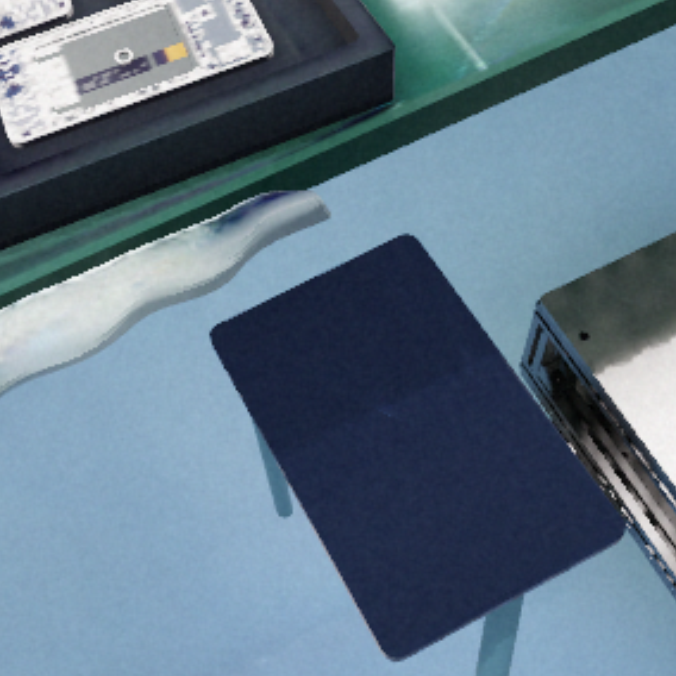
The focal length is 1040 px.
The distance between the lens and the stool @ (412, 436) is 88.6 cm.
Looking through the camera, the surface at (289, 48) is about 62.0 cm away.
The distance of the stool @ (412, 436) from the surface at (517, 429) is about 8.6 cm.
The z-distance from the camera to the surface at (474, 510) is 85.5 cm.
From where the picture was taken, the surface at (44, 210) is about 57.8 cm away.
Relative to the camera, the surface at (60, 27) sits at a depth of 62.7 cm.
